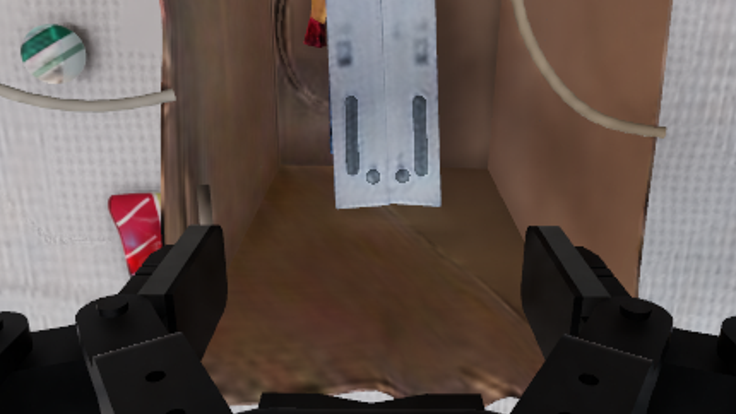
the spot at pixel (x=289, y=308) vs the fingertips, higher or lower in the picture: lower
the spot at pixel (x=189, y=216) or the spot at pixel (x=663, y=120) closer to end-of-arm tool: spot at pixel (x=189, y=216)
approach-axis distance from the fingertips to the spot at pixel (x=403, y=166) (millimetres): 206
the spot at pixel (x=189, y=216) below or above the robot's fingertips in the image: above
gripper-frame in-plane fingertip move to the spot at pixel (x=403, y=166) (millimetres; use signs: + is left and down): -16, 39
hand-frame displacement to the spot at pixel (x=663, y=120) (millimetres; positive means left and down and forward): -200, 32, 295
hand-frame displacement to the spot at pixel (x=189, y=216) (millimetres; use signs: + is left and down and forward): 63, 12, 59
